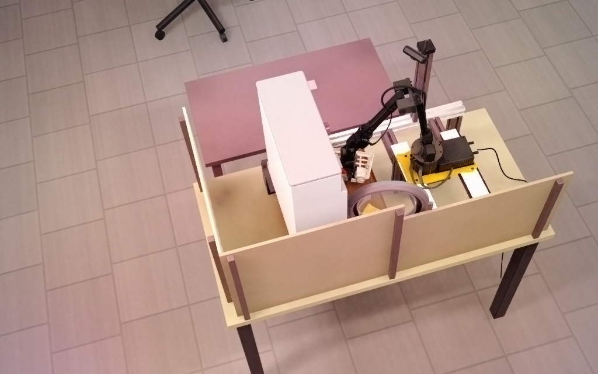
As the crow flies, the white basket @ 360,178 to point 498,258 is 1.14 meters.
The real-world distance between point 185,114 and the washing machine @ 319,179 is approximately 0.60 meters.
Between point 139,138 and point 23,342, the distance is 1.15 meters.
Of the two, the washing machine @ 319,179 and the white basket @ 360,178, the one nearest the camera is the washing machine.
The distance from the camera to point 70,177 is 3.56 meters.
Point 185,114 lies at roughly 2.25 meters from the camera.
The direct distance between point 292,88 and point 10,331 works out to 1.88 meters.
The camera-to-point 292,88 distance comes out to 2.03 meters.
